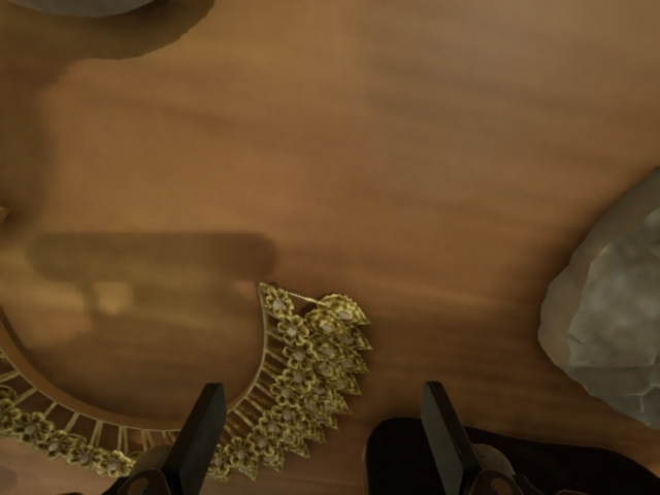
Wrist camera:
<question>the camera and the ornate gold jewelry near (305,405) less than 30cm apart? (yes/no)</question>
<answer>Yes.</answer>
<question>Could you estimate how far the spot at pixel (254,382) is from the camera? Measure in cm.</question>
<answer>The camera is 20cm from the spot at pixel (254,382).</answer>
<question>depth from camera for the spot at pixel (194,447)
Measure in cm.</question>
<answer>Somewhere near 10cm.</answer>
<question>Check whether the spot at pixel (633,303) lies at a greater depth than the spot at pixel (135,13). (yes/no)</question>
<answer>Yes.</answer>
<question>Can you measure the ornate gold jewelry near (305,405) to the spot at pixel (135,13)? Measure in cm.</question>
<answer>I'd say 23cm.</answer>
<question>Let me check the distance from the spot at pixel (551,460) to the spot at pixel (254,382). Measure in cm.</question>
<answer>That's roughly 23cm.</answer>
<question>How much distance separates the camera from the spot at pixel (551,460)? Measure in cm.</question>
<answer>Its depth is about 22cm.</answer>
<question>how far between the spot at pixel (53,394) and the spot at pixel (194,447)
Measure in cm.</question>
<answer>Roughly 19cm in a straight line.</answer>
